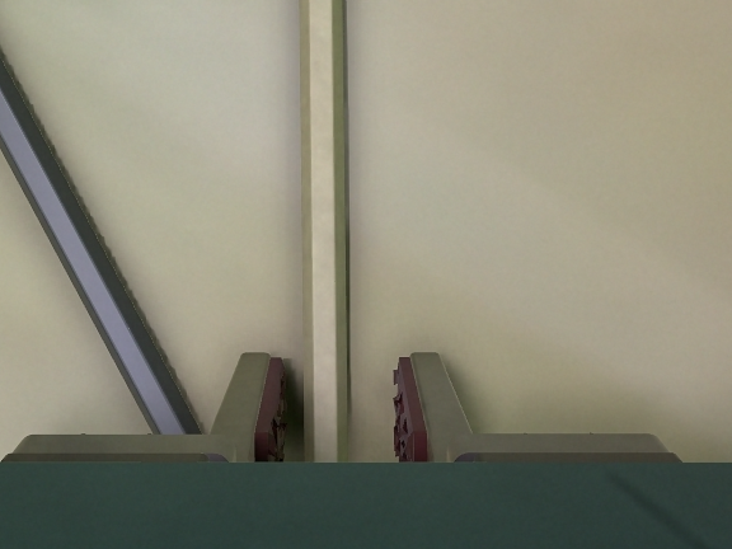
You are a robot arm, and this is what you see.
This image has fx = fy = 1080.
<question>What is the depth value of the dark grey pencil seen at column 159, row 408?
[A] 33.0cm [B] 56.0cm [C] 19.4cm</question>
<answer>[C]</answer>
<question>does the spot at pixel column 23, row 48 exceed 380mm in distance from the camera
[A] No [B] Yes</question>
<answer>[A]</answer>
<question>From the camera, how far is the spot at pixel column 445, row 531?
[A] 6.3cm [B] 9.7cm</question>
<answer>[B]</answer>
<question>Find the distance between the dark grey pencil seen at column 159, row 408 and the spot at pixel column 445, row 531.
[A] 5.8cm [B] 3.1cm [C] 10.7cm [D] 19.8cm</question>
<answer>[C]</answer>
